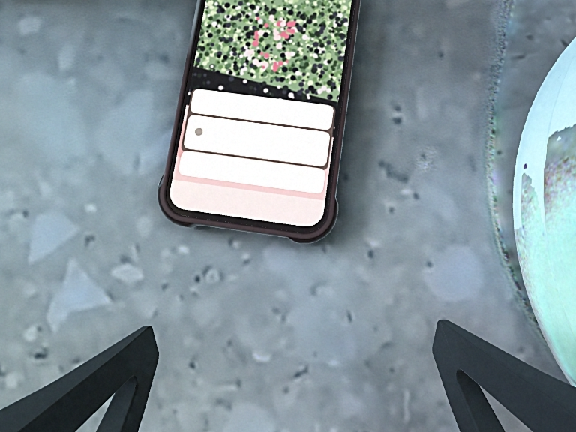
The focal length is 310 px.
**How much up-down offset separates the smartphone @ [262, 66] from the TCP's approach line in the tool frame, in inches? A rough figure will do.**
up: 3in

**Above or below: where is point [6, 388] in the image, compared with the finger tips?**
below

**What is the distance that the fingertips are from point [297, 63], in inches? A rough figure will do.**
roughly 5in

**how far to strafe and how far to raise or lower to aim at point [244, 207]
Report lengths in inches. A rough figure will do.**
left: 1in, then up: 1in

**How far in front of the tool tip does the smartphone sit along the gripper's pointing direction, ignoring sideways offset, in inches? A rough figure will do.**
roughly 3in

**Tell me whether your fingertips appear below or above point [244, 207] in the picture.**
below

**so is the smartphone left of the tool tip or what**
yes

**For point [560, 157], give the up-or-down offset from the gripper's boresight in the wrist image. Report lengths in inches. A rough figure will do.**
up: 2in

